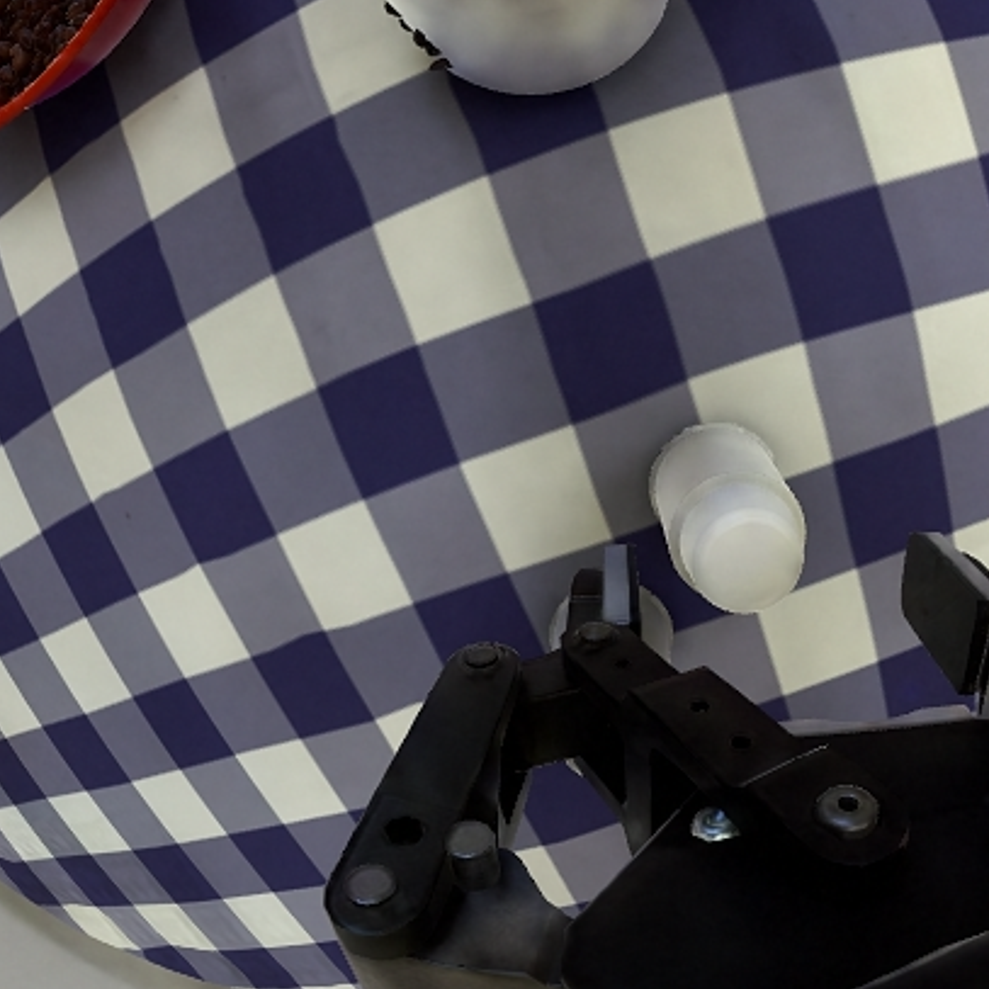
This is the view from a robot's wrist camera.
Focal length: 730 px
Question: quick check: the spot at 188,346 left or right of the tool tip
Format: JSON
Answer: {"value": "left"}

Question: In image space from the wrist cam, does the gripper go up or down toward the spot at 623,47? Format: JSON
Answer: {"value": "up"}

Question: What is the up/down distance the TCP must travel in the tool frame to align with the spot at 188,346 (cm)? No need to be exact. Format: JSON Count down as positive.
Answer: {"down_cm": -5}

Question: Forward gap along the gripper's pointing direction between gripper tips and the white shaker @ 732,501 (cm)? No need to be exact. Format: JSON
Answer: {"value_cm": 2}

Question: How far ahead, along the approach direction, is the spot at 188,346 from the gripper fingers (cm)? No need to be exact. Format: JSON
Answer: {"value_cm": 9}

